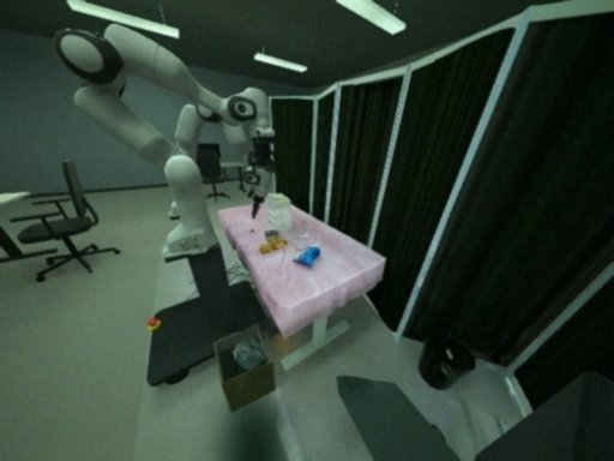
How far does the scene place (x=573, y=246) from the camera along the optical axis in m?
0.792

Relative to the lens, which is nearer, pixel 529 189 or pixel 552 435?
pixel 552 435

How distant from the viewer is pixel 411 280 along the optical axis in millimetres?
1159

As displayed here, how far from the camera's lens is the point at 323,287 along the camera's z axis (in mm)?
868

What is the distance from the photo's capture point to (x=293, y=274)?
0.948 meters

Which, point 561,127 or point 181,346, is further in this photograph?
point 181,346

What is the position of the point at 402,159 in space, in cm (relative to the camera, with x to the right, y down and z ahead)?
(60.4, -45.2, 114.2)

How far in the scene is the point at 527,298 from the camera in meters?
0.946

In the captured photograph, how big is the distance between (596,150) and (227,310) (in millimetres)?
1712

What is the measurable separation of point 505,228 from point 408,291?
60.0cm

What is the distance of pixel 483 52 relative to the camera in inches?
27.13

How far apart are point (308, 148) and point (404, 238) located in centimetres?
142.2

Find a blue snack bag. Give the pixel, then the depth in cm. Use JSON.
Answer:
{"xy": [305, 258], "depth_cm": 100.5}

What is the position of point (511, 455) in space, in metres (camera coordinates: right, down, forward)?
(0.470, 0.517, 0.414)

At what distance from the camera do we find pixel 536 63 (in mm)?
621

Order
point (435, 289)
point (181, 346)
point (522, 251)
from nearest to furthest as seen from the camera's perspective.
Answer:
point (522, 251) < point (435, 289) < point (181, 346)

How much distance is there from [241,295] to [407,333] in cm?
132.2

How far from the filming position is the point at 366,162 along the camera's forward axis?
4.776 feet
